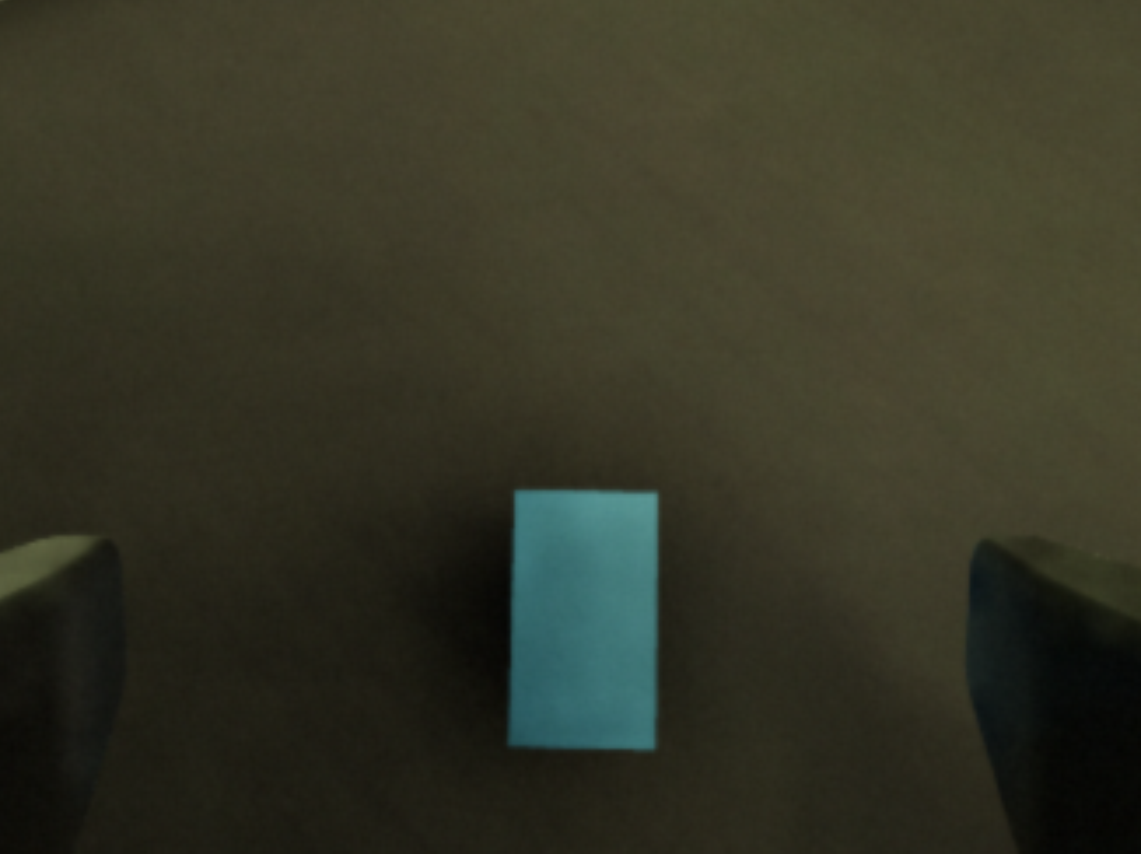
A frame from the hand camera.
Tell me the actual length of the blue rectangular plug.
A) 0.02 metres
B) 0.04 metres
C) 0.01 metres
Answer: A
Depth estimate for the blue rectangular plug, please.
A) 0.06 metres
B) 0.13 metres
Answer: B
